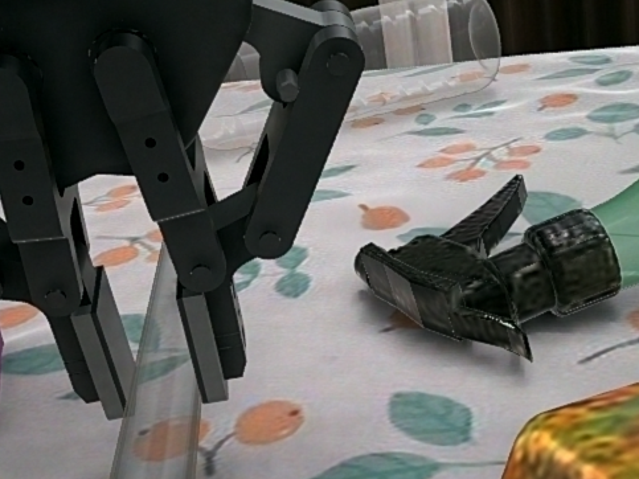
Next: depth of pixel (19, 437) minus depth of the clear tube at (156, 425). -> 3.0 inches
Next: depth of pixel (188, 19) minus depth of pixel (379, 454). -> -2.2 inches
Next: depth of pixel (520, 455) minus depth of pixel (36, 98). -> -1.3 inches
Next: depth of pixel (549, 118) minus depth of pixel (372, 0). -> -14.1 inches
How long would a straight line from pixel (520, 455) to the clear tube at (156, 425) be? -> 3.6 inches
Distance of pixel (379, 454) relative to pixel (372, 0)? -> 27.5 inches
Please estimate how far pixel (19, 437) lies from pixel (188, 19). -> 6.3 inches
